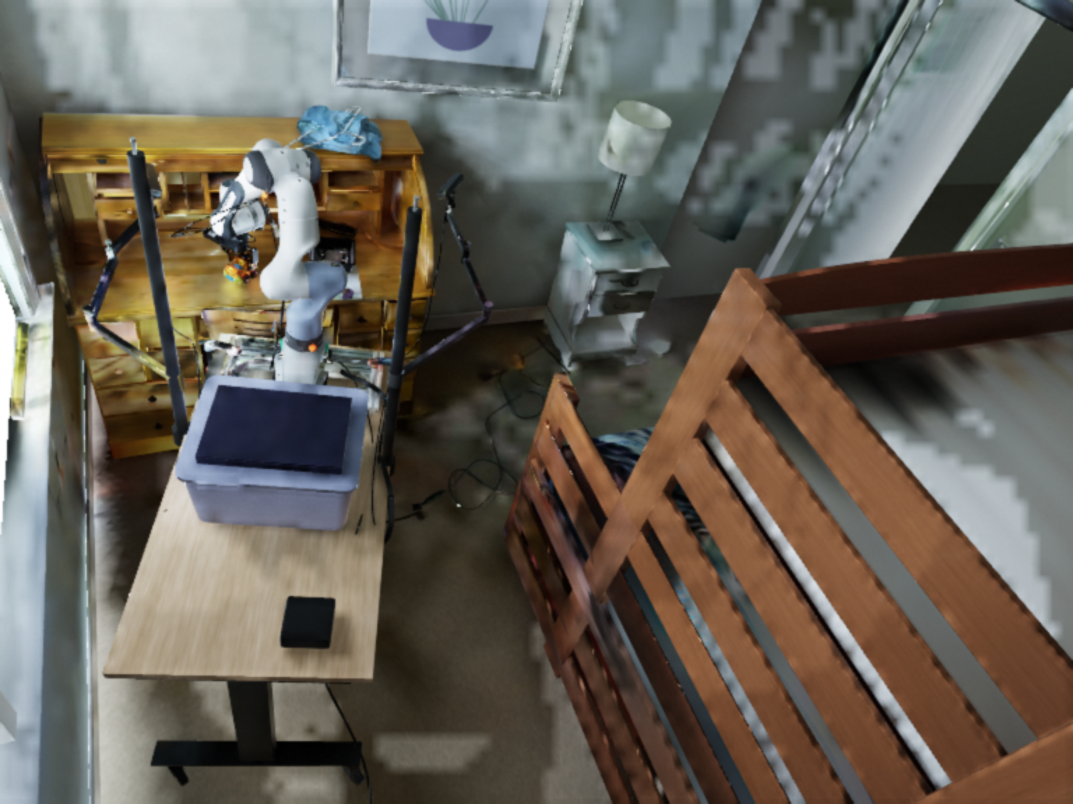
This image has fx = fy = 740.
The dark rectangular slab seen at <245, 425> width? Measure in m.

0.36 metres

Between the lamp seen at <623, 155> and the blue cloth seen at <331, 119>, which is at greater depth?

The lamp

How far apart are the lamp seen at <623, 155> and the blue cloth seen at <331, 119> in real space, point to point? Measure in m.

1.24 metres

